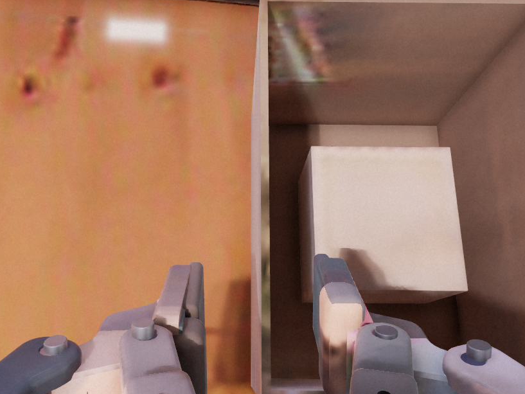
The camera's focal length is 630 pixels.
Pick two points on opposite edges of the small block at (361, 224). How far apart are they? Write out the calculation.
True size ≈ 7.2 cm
Endpoints: (298, 224), (460, 224)
Size in the image = 460 - 298 = 162 px
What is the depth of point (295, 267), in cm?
30.4
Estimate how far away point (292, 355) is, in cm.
28.9
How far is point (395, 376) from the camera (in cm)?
11.5
